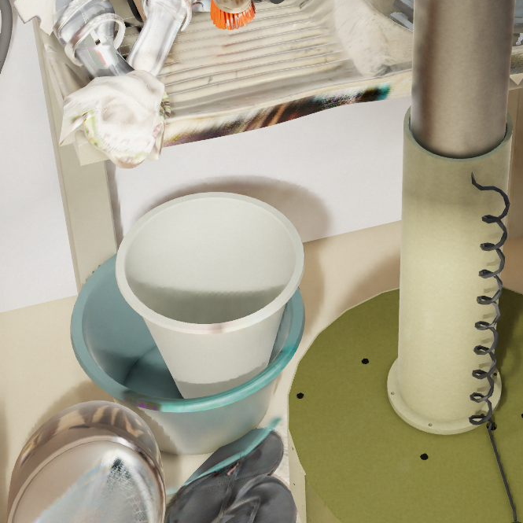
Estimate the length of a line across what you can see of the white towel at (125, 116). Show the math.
True span: about 15.5 cm
Edges: (63, 101), (165, 127)
Span in pixels = sqrt((165 - 63)^2 + (127 - 101)^2) = 105 px
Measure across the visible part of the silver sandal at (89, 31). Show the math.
True span: about 9.6 cm
Edges: (63, 47), (117, 15)
Span in pixels = sqrt((117 - 63)^2 + (47 - 15)^2) = 63 px
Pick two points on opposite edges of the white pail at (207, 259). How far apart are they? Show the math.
True span: about 35.0 cm
Edges: (172, 199), (268, 362)
Span in pixels = sqrt((268 - 172)^2 + (362 - 199)^2) = 189 px
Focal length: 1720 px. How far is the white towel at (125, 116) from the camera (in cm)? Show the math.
Depth = focal length * true span / span in pixels = 1720 * 15.5 / 105 = 253.9 cm
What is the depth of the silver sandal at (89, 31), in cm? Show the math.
Depth = focal length * true span / span in pixels = 1720 * 9.6 / 63 = 262.1 cm
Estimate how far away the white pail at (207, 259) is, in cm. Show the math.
Depth = focal length * true span / span in pixels = 1720 * 35.0 / 189 = 318.5 cm
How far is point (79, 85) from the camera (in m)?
2.64
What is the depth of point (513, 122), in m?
3.39
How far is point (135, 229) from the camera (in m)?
3.14
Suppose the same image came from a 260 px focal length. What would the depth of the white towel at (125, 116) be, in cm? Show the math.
Depth = focal length * true span / span in pixels = 260 * 15.5 / 105 = 38.4 cm
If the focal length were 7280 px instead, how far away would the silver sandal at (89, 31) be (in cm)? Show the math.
Depth = focal length * true span / span in pixels = 7280 * 9.6 / 63 = 1109.3 cm
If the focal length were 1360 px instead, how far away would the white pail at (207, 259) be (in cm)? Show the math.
Depth = focal length * true span / span in pixels = 1360 * 35.0 / 189 = 251.9 cm
